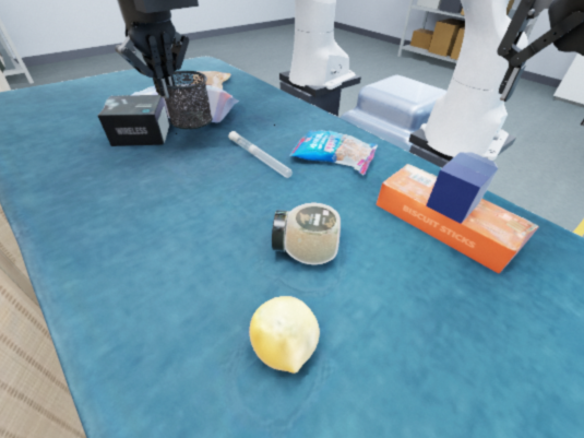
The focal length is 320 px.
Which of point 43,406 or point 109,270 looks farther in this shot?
point 43,406

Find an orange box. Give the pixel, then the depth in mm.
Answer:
[490, 233], 445 mm

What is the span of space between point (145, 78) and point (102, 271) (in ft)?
2.508

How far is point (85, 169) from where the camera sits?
63.2 cm

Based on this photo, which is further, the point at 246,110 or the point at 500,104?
the point at 246,110

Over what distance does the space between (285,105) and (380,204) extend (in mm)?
467

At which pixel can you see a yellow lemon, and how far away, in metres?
(273, 339), 0.313 metres

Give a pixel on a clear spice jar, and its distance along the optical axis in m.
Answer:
(309,243), 0.423 m

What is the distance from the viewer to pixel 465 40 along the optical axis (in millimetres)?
584

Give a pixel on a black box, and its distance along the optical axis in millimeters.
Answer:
(128, 129), 675 millimeters

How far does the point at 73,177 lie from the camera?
2.010 ft

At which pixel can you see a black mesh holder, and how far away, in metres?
(182, 121), 0.648 metres

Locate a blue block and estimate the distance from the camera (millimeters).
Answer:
[454,199], 449 millimeters

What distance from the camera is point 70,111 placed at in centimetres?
81.4

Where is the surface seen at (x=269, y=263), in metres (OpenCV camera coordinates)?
(-0.032, 0.066, 0.464)

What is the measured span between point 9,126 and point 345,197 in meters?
0.771

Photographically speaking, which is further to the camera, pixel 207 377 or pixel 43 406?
pixel 43 406

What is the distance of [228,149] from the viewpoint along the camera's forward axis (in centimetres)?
70.1

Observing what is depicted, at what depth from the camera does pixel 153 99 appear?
712 mm

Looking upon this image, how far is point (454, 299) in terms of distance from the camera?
0.419 meters

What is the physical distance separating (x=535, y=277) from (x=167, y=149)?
715mm

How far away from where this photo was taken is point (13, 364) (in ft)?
1.949

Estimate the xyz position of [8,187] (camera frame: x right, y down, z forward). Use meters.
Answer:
(-0.497, -0.055, 0.587)
